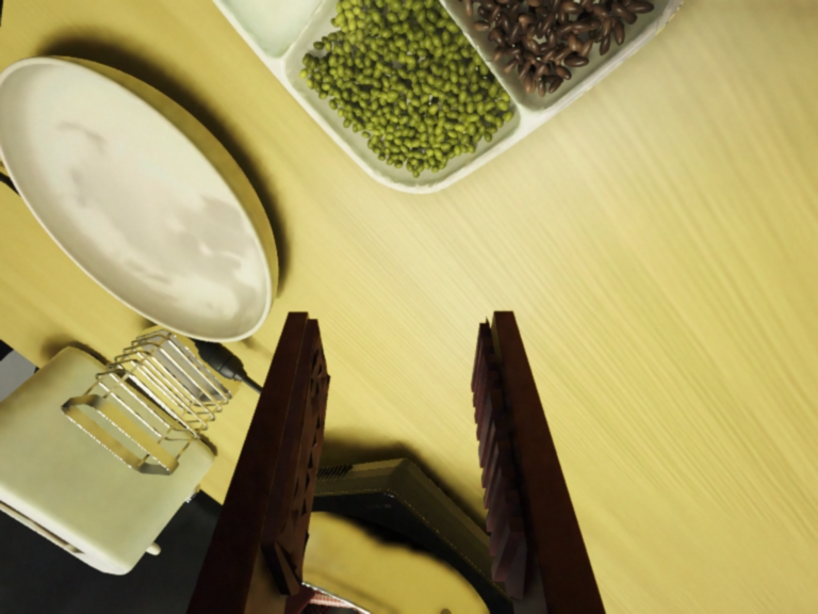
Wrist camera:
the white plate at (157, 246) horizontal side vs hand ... left
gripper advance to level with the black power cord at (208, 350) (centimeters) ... 19.8
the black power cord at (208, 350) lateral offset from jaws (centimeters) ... left: 16.4
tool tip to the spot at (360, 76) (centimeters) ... 16.1
